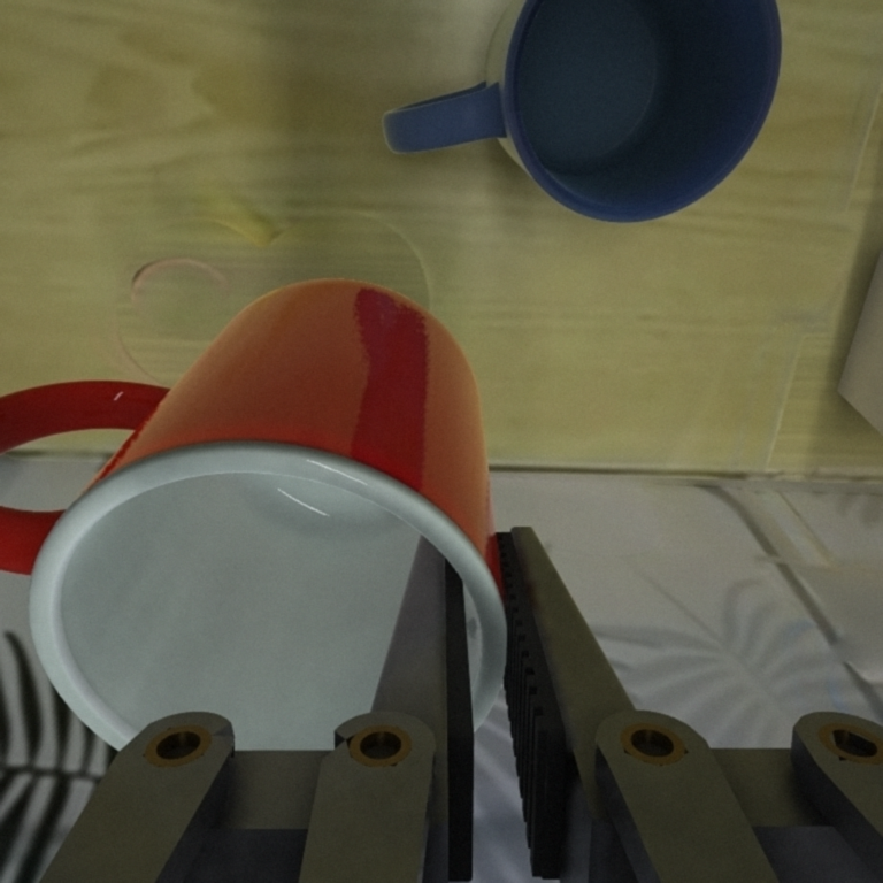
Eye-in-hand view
Query: How much does the wrist need to advance for the fingertips to be even with the navy blue mug seen at 554,86?
Result: About 0.176 metres
Query: Homework: given the wrist camera view, must the robot's hand move up or down to point directly at the navy blue mug seen at 554,86?
Result: Up
Query: Should the hand be moved left or right to match up with the navy blue mug seen at 554,86?
Result: Right
